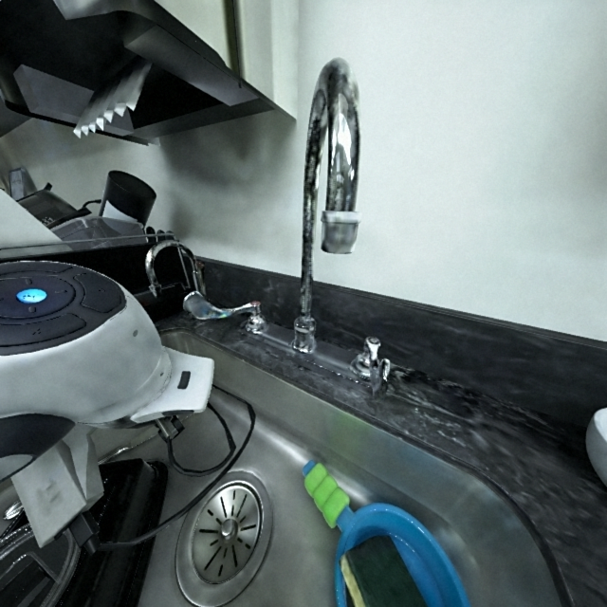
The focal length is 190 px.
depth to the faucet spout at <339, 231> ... 10.4 cm.
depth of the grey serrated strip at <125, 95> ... 19.7 cm.
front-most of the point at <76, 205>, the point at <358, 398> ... The point at <358, 398>.
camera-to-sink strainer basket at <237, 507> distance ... 27.3 cm.
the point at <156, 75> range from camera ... 24.5 cm.
